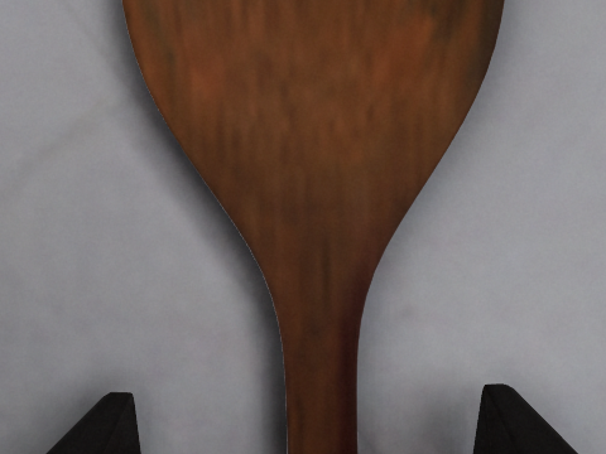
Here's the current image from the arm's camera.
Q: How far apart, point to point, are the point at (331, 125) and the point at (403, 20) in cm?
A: 1.5 cm.
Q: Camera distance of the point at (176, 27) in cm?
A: 10.8 cm.
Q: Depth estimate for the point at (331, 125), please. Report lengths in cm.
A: 11.0 cm.
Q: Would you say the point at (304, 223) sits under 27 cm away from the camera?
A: Yes.
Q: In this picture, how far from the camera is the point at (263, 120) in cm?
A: 11.0 cm.
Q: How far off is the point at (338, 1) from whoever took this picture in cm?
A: 11.2 cm.
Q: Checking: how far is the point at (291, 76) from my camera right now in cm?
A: 11.2 cm.
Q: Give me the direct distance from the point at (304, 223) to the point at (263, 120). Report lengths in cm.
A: 1.3 cm.
